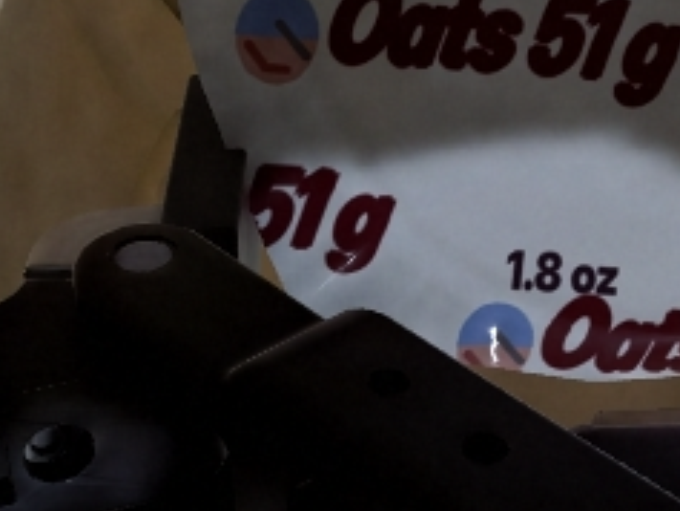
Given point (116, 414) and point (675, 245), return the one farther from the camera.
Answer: point (675, 245)
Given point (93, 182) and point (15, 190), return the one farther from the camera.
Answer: point (93, 182)
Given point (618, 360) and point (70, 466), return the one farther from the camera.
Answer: point (618, 360)
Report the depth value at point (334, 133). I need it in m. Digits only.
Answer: 0.136
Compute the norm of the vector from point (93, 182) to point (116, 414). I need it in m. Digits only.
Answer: 0.225
